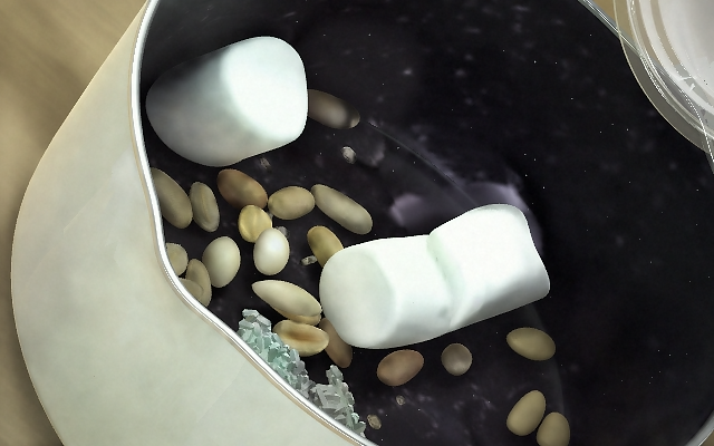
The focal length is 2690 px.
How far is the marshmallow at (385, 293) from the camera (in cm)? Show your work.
Physical span ≈ 2.7 cm
Endpoints: (373, 240), (397, 346)
Apparent span = √((397 - 373)² + (346 - 240)²) = 109 px
Distance = focal length × physical span / apparent span = 2690 × 2.7 / 109 = 66.6 cm
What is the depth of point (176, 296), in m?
0.563
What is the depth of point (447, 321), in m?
0.673
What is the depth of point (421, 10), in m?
0.687
